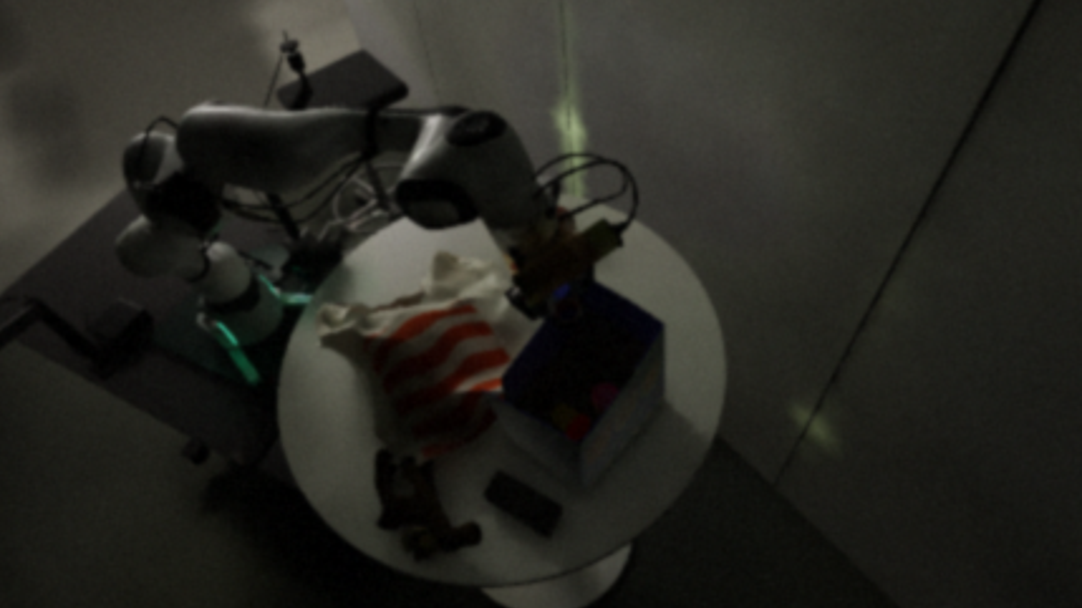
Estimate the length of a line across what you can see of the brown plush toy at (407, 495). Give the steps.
True span ≈ 20.9 cm
Edge pixels: (376, 451), (447, 552)
Apparent span = √((447 - 376)² + (552 - 451)²) = 123 px
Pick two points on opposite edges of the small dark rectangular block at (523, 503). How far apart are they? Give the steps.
True span ≈ 12.7 cm
Edge pixels: (489, 483), (556, 523)
Apparent span = √((556 - 489)² + (523 - 483)²) = 78 px
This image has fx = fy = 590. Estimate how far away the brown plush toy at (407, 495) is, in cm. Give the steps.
Distance = focal length · true span / apparent span = 590 · 20.9 / 123 = 100.3 cm
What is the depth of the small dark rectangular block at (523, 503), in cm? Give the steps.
Distance = focal length · true span / apparent span = 590 · 12.7 / 78 = 96.1 cm
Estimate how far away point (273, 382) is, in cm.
131.5
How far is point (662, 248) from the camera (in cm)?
130.9
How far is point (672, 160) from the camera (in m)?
1.511
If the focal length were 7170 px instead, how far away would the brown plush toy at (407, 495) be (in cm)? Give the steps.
Distance = focal length · true span / apparent span = 7170 · 20.9 / 123 = 1218.3 cm
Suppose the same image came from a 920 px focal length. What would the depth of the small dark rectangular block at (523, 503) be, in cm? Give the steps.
Distance = focal length · true span / apparent span = 920 · 12.7 / 78 = 149.8 cm
